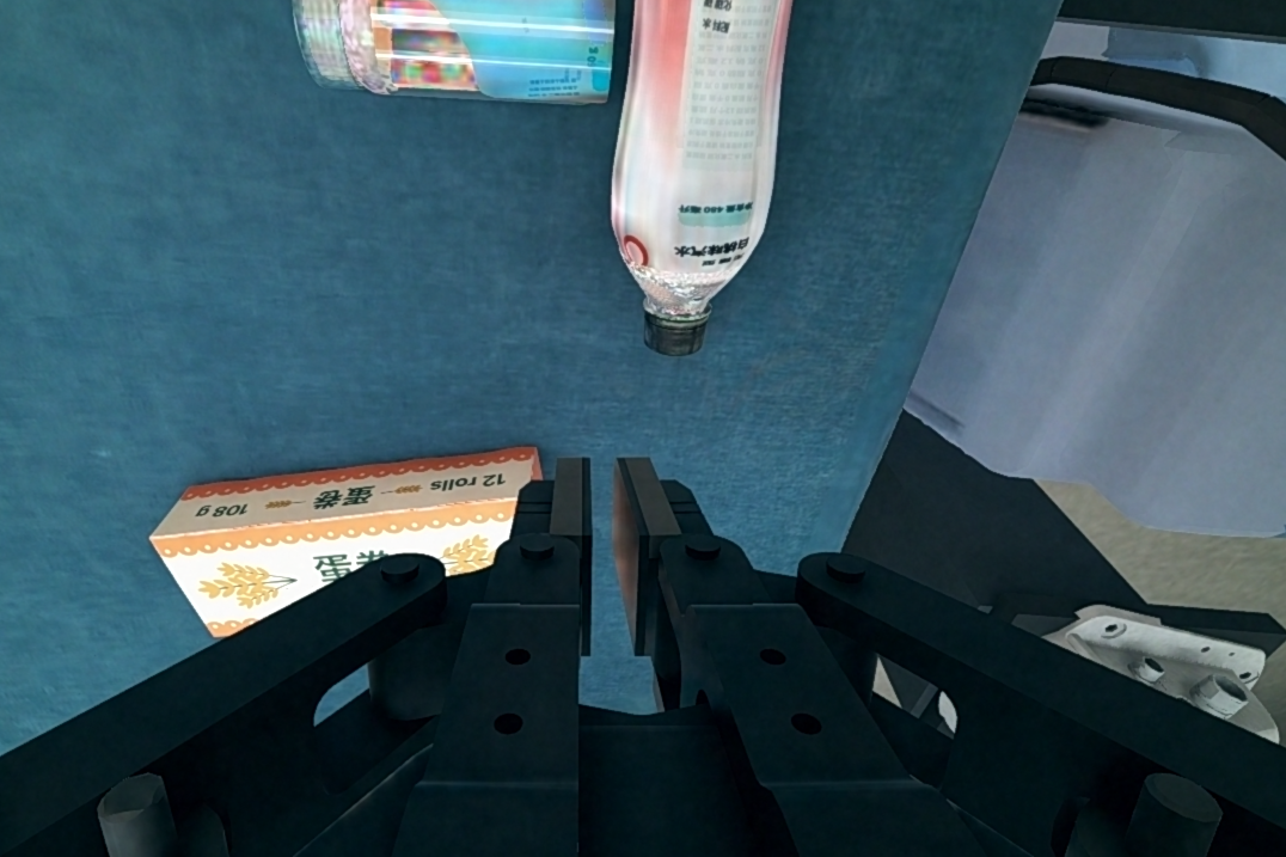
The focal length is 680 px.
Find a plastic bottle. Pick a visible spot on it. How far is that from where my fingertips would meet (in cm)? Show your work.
Where the fingertips would meet: at (603, 515), depth ≈ 13.5 cm
Plastic bottle: at (727, 114), depth ≈ 25.0 cm
Ahead = object depth - fingertip depth = 25.0 - 13.5 = 11.5 cm
Right of the fingertips ≈ 5.3 cm
Down from the fingertips ≈ -13.3 cm
Distance = sqrt(ahead^2 + right^2 + down^2) = sqrt(11.5^2 + 5.3^2 + (-13.3)^2) = 18.4 cm
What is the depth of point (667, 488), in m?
0.131
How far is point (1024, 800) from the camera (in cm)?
7.1
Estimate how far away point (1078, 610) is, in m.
0.479
